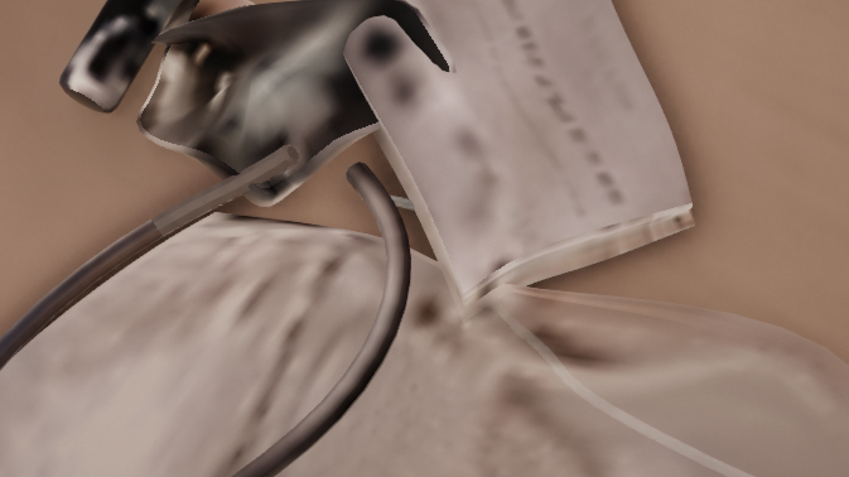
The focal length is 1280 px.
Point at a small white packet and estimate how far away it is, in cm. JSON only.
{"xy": [570, 184], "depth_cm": 35.1}
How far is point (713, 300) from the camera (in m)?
0.356
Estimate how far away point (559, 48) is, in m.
0.372
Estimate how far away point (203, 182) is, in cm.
38.5
